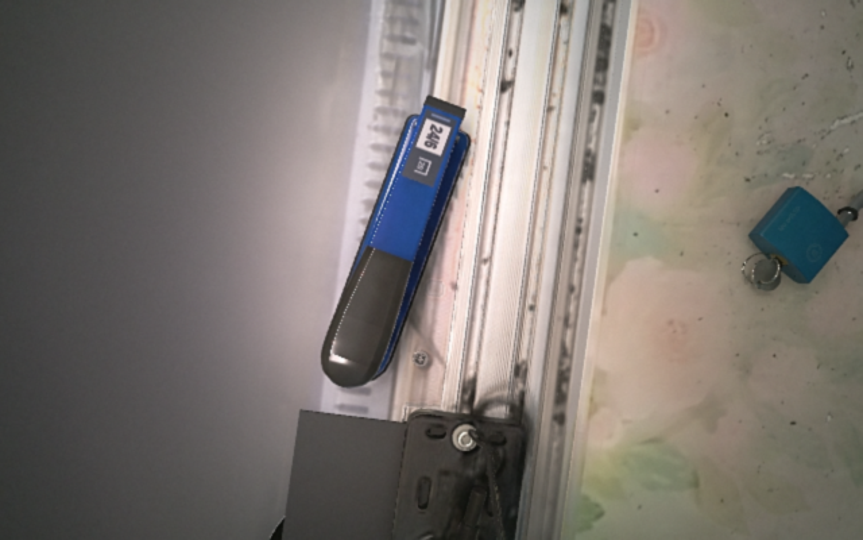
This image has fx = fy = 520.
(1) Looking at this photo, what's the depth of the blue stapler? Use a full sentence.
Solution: The camera sees the blue stapler at a depth of 25.7 centimeters.
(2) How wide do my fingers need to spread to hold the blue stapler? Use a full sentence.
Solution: Side to side, the width of the blue stapler is about 4.0 centimeters.
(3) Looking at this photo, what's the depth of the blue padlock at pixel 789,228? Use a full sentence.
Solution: The depth of the blue padlock at pixel 789,228 is 30.3 centimeters.
